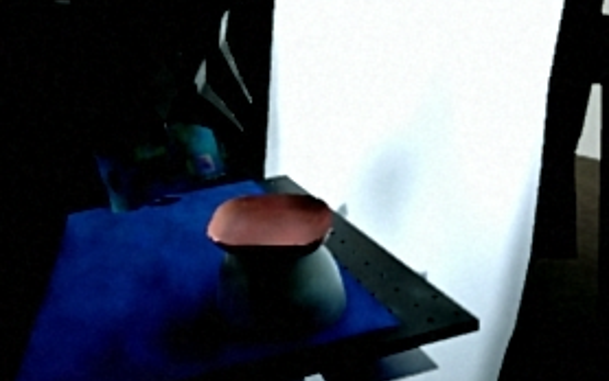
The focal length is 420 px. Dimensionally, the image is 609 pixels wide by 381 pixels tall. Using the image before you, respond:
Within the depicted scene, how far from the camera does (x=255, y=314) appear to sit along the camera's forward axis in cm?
46.2

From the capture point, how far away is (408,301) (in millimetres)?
534

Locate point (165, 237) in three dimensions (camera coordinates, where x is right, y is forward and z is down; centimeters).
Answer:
(-23.3, 66.8, 7.6)

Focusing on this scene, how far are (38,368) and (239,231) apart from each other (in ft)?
0.832

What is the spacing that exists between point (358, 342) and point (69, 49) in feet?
1.570

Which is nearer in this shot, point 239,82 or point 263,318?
point 239,82

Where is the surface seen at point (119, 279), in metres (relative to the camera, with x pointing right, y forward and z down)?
(-0.258, 0.558, 0.122)

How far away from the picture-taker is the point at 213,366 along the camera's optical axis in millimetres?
427

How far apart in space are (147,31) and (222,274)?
0.323 m

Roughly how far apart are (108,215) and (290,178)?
376mm

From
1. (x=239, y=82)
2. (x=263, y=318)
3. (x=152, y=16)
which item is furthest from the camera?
(x=263, y=318)

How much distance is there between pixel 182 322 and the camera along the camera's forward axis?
481 millimetres

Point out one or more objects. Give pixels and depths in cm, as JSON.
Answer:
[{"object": "pink dish", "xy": [255, 220], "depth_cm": 53.8}, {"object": "blue cloth", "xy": [152, 325], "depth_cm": 47.6}]

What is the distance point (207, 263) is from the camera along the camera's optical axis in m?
0.596

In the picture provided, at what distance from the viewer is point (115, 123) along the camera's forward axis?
0.665 ft

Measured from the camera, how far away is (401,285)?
1.838 ft

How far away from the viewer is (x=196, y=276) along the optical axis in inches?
22.31
